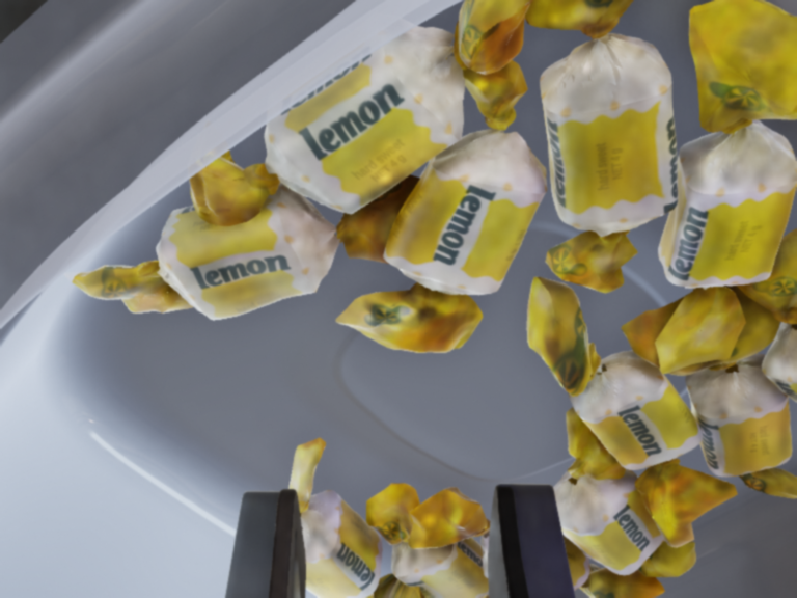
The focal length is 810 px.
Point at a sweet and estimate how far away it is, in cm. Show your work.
Location: (469, 202)
Edges: (415, 186), (521, 241)
Apparent size = sqrt((521 - 415)^2 + (241 - 186)^2) = 119 px
Actual size ≈ 1.6 cm
Distance = focal length * actual size / apparent size = 810 * 1.6 / 119 = 10.9 cm
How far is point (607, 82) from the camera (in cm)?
9.3
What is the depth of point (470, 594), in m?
0.167
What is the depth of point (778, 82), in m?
0.091
